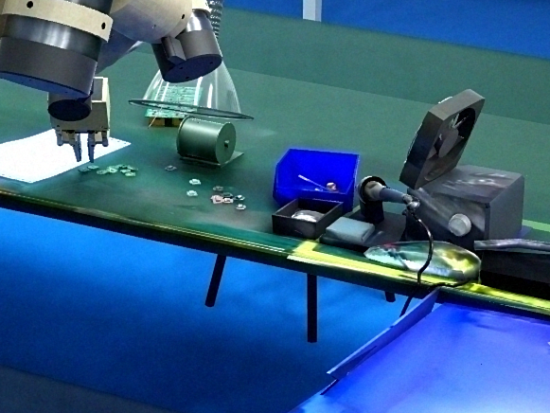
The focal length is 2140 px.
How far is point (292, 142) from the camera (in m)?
3.270
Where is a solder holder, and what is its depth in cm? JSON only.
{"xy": [202, 139], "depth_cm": 315.4}
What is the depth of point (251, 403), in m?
4.031
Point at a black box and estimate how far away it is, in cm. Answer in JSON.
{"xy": [523, 280], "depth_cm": 272.7}
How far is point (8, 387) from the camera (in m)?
4.083
